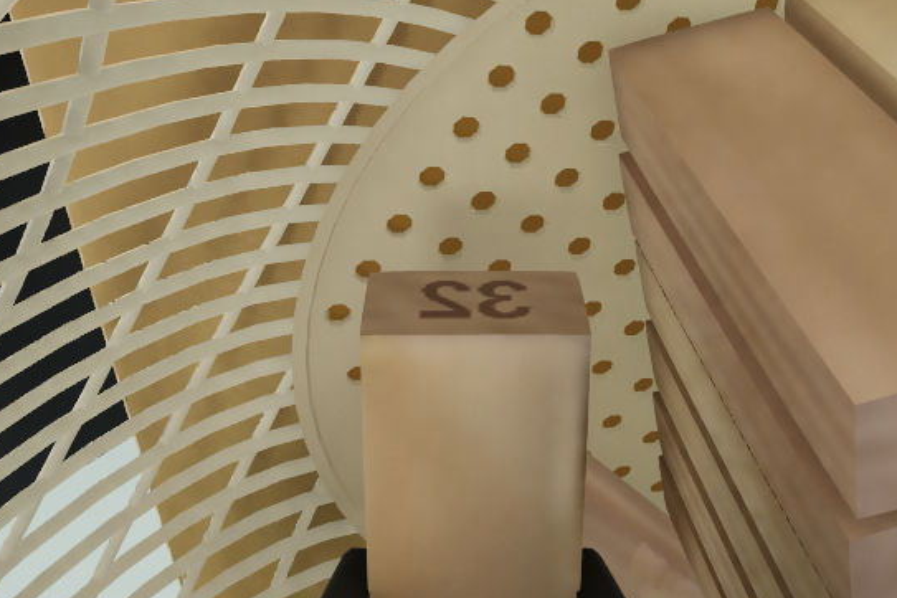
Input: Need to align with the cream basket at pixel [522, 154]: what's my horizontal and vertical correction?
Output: 0.7cm right, then 2.9cm up
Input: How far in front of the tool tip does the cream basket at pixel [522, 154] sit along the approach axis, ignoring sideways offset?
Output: 4.7cm
